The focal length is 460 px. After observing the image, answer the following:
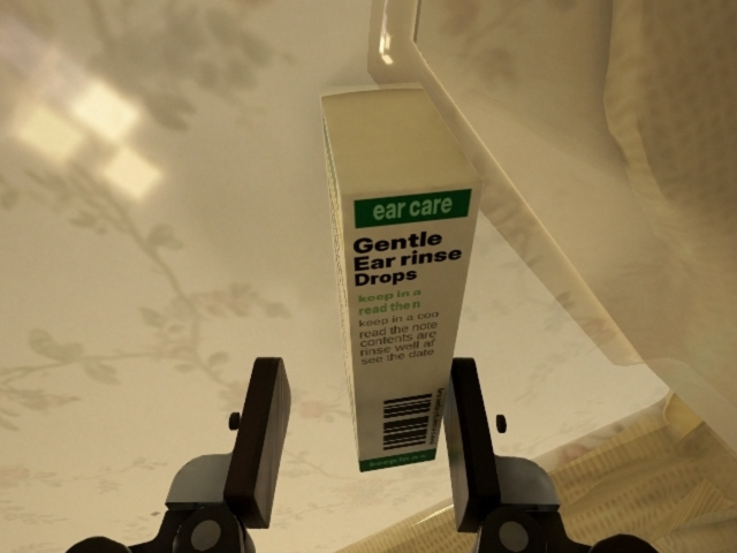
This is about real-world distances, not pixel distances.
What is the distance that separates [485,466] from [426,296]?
3.9 cm

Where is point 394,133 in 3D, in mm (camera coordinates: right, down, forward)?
(5, -27, 85)

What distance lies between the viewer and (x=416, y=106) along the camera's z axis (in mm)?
94

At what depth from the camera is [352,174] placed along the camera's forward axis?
0.245 ft

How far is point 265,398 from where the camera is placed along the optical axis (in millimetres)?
110

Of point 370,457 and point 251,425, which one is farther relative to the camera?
point 370,457

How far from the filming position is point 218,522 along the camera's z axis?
8.9cm

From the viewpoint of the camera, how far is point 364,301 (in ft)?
0.284

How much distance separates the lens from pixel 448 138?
0.083 meters

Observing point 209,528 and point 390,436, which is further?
point 390,436

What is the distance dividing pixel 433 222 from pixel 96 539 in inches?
3.33

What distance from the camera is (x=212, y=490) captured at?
0.315 feet

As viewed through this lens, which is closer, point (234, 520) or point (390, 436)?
point (234, 520)

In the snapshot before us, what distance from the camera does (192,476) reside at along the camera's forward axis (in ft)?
0.323

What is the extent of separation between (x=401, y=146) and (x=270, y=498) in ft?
0.280

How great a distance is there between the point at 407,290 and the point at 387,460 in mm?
68

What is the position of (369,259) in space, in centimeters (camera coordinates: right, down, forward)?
(0.0, -0.3, 8.0)
